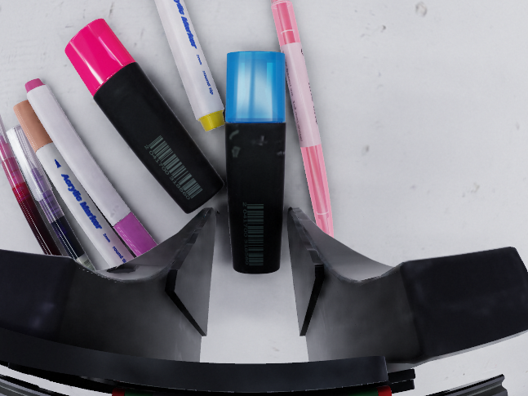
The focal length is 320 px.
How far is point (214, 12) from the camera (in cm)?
14.2
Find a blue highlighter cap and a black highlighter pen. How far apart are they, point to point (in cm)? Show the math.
Blue highlighter cap: pixel (249, 91), depth ≈ 13.4 cm
Black highlighter pen: pixel (256, 217), depth ≈ 14.8 cm
Gap in the image plane ≈ 5.5 cm
Depth gap = 14.8 − 13.4 = 1.4 cm
Straight-line distance = √(gap in the image plane² + depth gap²) = √(5.5² + 1.4²) = 5.7 cm
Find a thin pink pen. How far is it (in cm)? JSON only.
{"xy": [299, 104], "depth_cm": 14.3}
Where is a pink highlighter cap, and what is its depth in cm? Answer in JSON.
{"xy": [99, 51], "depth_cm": 12.7}
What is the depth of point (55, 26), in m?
0.138
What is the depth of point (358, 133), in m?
0.157
